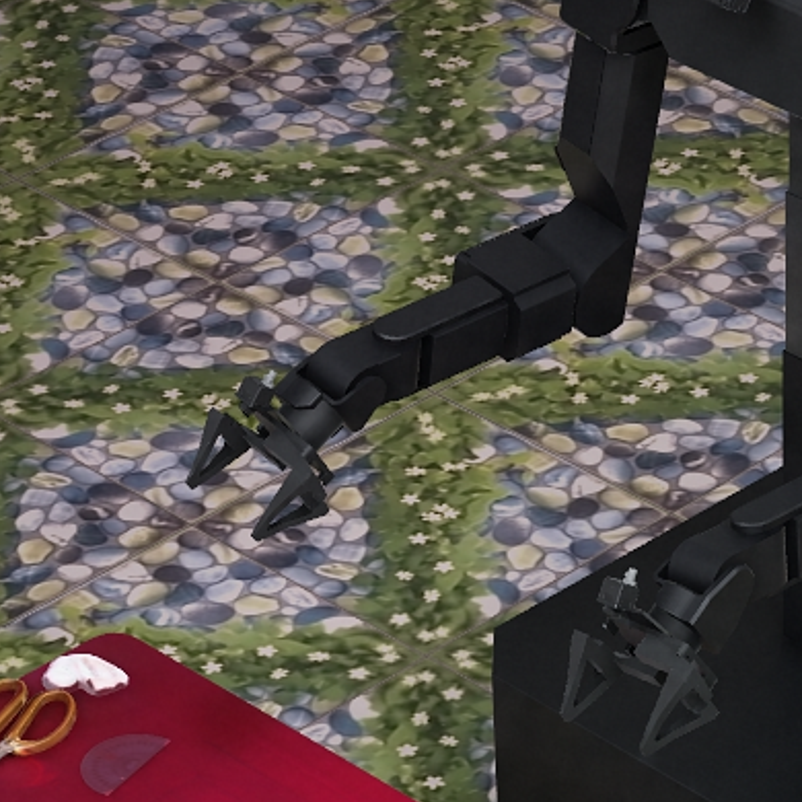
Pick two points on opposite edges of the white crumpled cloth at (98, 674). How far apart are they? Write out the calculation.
True size ≈ 7.7 cm
Opposite edges: (47, 670), (127, 677)
Apparent size = √((127 - 47)² + (677 - 670)²) = 80 px
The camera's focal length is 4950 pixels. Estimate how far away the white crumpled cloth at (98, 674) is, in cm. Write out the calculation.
Depth = focal length × true size / apparent size = 4950 × 7.7 / 80 = 476.4 cm
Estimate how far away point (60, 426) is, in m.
6.08
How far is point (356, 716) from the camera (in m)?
5.54
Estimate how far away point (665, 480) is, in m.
5.93
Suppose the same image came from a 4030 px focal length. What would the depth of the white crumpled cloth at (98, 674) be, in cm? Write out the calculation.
Depth = focal length × true size / apparent size = 4030 × 7.7 / 80 = 387.9 cm
